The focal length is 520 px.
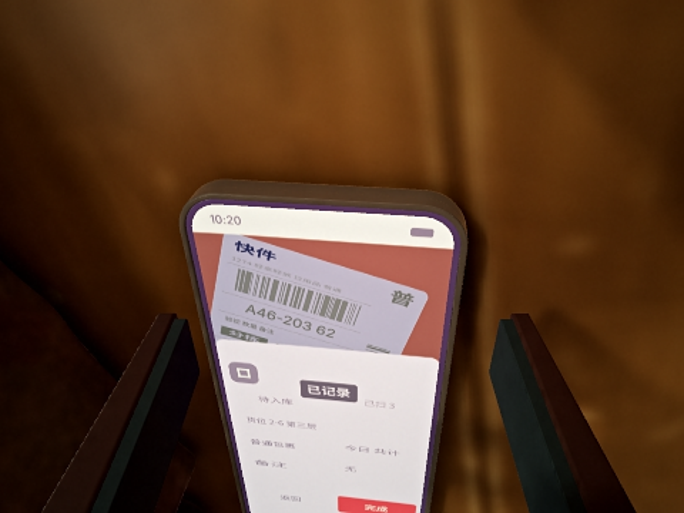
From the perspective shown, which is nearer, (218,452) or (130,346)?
(130,346)

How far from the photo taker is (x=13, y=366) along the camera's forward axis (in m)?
0.16

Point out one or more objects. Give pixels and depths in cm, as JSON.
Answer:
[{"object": "smartphone", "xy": [267, 258], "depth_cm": 14.5}]

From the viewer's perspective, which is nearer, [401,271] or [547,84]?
[547,84]

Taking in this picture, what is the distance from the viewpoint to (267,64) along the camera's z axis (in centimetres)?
12.5

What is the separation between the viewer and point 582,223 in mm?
136

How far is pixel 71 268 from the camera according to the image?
172 mm

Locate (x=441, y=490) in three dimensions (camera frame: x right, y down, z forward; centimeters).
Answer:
(4.1, 9.6, 21.2)

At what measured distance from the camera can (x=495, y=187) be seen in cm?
13.4

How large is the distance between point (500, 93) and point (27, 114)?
125 millimetres

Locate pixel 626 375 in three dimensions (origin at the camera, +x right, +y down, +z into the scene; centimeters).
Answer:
(9.1, 3.8, 16.3)

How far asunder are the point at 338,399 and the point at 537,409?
83 millimetres

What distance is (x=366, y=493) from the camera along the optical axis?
0.660 feet

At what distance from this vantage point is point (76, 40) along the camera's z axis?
0.13 meters

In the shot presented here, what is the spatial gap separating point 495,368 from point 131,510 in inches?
3.44

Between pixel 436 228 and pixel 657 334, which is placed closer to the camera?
pixel 436 228

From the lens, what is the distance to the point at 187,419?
209 millimetres

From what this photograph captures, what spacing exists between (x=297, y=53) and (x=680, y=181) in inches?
3.90
